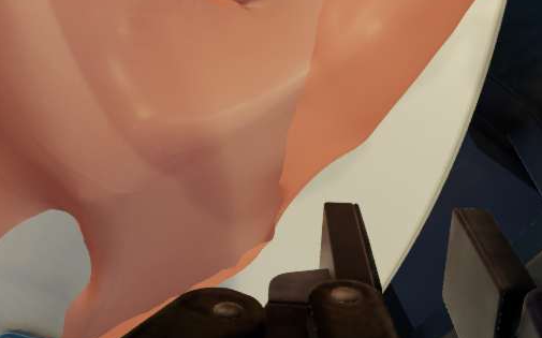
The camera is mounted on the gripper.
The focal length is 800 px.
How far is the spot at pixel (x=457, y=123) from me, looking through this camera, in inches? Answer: Around 14.0 inches.
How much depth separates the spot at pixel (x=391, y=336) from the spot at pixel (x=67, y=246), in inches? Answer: Around 10.8 inches deeper.
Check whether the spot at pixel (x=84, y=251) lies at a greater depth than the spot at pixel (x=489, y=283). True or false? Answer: true
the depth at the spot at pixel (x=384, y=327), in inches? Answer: Maybe 4.6 inches.
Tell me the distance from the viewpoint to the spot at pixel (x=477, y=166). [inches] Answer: Approximately 53.3 inches.
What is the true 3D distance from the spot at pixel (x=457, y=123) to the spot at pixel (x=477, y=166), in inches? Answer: It's about 40.7 inches.
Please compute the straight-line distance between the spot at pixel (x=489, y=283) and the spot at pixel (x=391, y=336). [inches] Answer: Somewhere around 1.3 inches.
